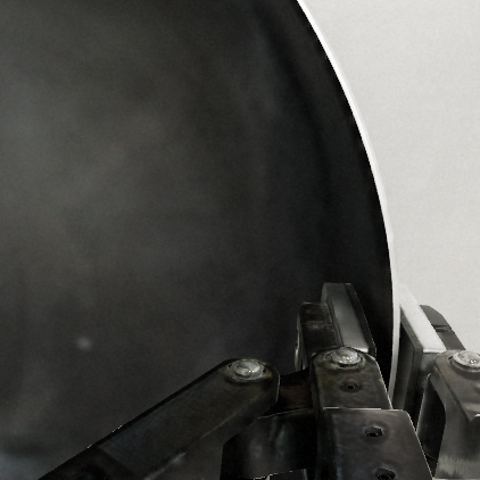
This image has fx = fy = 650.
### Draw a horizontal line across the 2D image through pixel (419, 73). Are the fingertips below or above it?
Below.

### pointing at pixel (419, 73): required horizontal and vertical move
1.1 inches right / 2.0 inches up.

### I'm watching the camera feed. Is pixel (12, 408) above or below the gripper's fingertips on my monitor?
Below.

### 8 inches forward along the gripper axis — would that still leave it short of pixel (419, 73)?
No.

